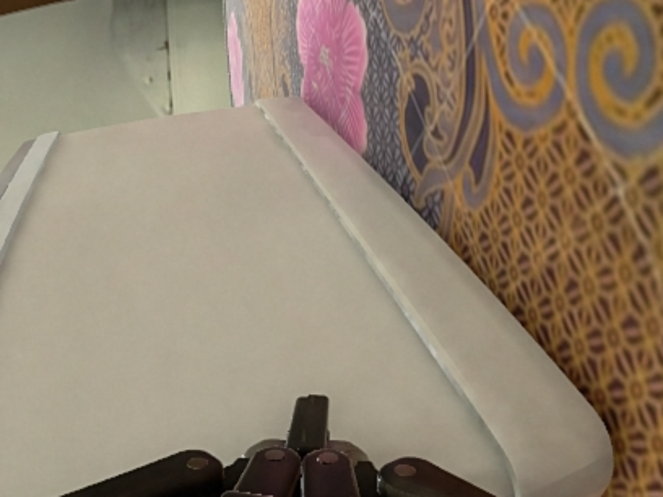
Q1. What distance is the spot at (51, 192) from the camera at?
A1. 362 mm

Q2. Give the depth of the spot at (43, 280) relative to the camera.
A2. 261 mm

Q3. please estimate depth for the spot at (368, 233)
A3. 293 mm

